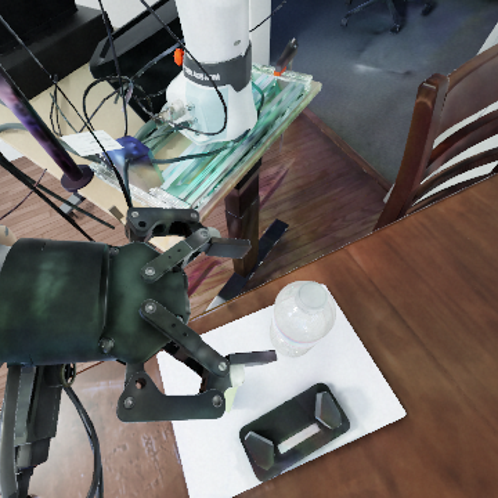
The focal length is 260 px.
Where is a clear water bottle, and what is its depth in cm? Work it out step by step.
Position in the image: (302, 331)
Opposite edges: (277, 296), (320, 339)
Size in the image = sqrt((320 - 277)^2 + (339 - 296)^2) = 61 px
True size: about 5.8 cm
Distance from the camera = focal length * true size / size in the image = 260 * 5.8 / 61 = 24.7 cm
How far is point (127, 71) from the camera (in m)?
0.546
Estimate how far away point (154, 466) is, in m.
0.356
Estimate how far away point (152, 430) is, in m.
0.377
